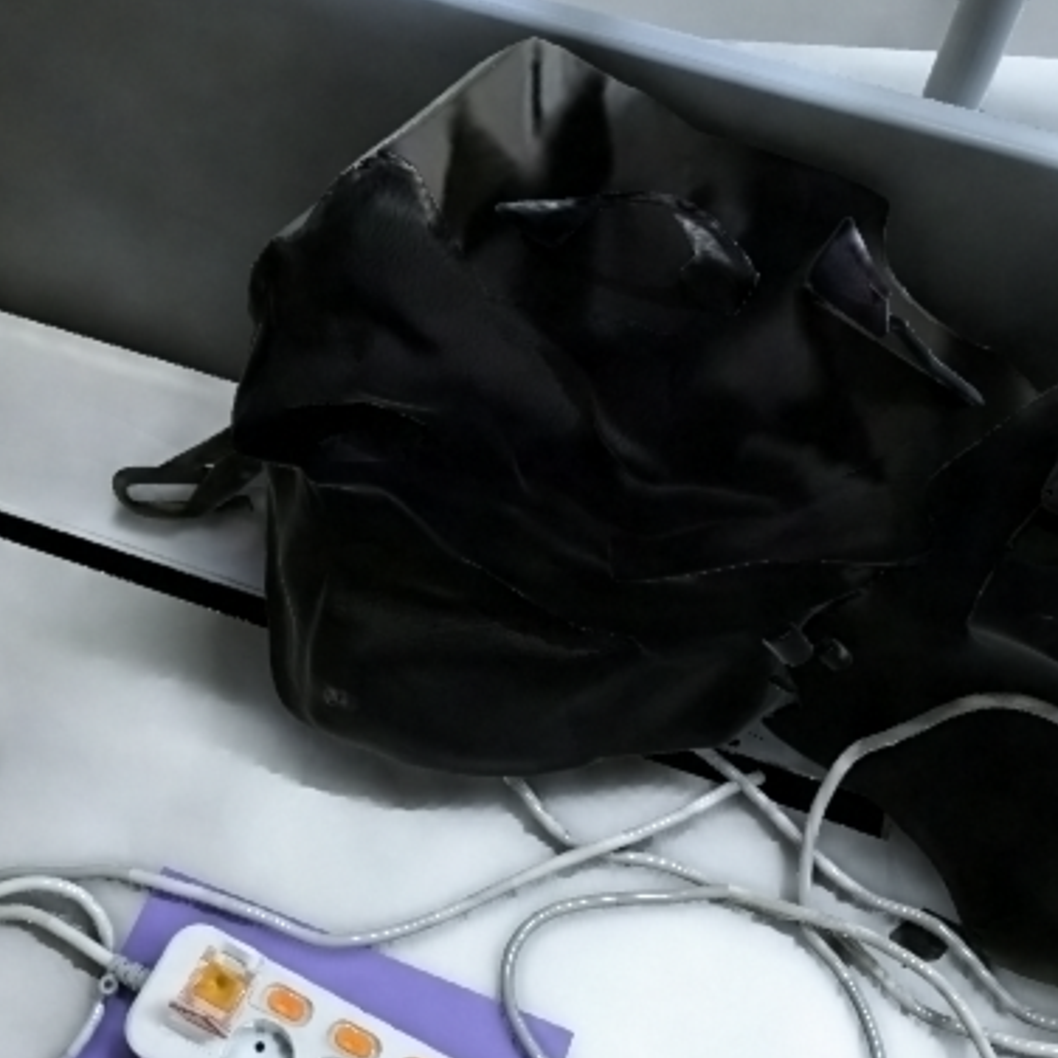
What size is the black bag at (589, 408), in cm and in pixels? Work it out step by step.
Real size ≈ 41.2 cm
Edge pixels: (351, 745), (772, 152)
Size in the image = sqrt((772 - 351)^2 + (745 - 152)^2) = 727 px
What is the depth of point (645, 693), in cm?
85.9
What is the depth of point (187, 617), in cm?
100.7
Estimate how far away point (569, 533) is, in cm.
77.7
